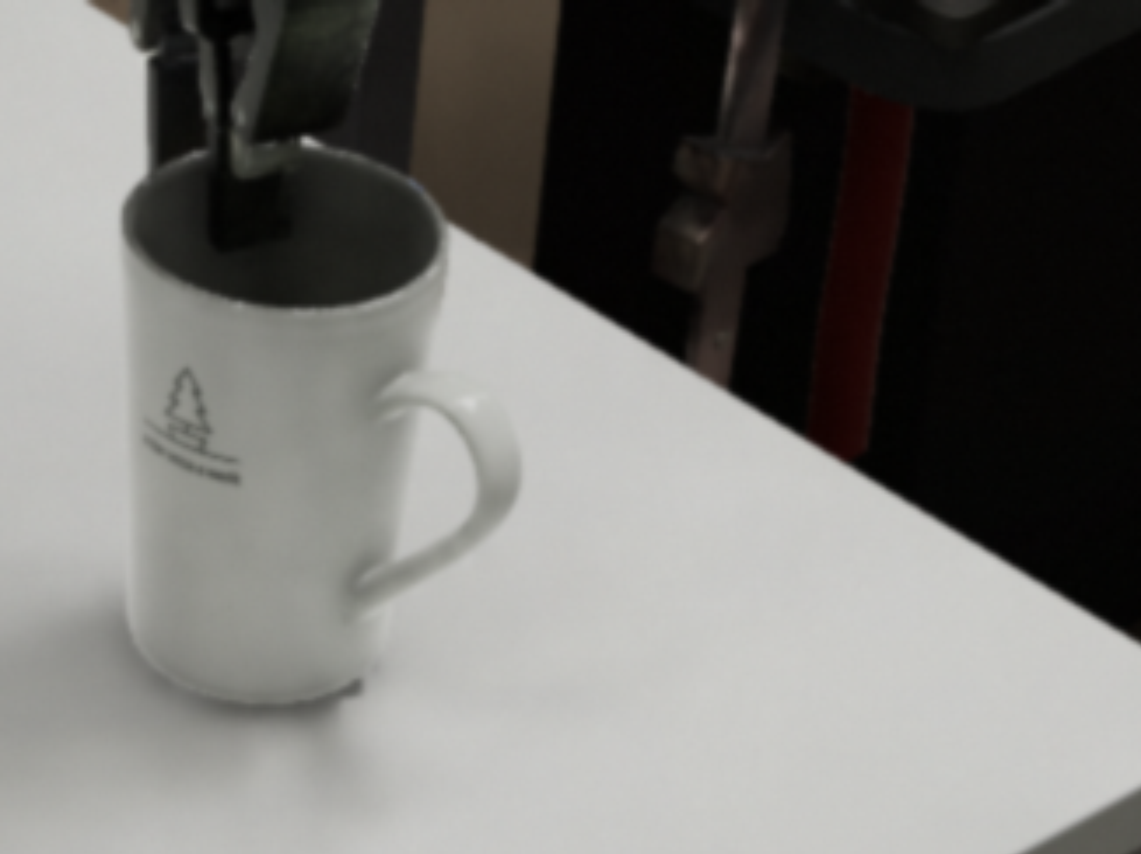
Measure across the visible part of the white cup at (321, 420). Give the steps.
Physical size ~ 14.3 cm
Edges: (315, 147), (327, 692)
Size in the image = sqrt((327 - 315)**2 + (692 - 147)**2) = 545 px
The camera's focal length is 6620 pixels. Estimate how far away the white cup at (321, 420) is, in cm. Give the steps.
Depth = focal length * physical size / size in the image = 6620 * 14.3 / 545 = 173.7 cm
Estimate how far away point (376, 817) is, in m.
1.711
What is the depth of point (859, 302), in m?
2.101
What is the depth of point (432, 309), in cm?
169.5
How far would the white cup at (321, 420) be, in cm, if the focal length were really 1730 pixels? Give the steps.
Depth = focal length * physical size / size in the image = 1730 * 14.3 / 545 = 45.4 cm
